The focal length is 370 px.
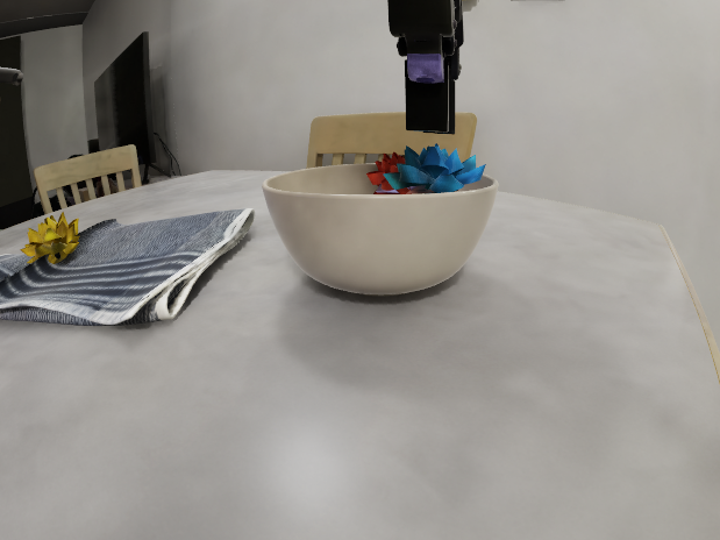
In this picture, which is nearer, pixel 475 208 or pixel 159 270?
pixel 475 208

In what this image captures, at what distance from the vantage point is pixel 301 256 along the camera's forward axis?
0.690ft

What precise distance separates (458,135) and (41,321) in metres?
0.695

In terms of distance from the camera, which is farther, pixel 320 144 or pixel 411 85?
pixel 320 144

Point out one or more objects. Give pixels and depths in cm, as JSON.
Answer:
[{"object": "chair", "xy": [122, 156], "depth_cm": 122.0}, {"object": "folded gray blue towel", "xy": [129, 276], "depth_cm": 25.8}, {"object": "yellow gift bow", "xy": [44, 243], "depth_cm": 27.6}, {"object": "cream bowl", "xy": [323, 226], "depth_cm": 18.3}, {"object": "blue gift bow", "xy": [440, 169], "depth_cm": 21.3}, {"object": "television", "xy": [133, 66], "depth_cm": 136.6}]

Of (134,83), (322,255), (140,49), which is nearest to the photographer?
(322,255)

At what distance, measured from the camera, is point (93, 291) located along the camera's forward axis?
0.232 metres

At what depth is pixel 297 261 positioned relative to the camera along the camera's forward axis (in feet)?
0.730

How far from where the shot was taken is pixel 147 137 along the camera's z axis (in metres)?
1.421

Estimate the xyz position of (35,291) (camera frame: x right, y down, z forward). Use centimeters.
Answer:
(-28.2, 1.4, 23.7)

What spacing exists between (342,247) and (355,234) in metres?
0.011

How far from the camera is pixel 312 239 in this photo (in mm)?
193

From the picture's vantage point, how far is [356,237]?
182 mm

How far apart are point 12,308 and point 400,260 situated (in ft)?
0.980

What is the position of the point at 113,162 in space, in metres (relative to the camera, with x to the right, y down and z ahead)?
(-0.958, -0.433, 1.195)

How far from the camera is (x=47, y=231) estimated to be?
27.0cm

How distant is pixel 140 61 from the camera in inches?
51.13

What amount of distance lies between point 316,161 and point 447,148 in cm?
34.9
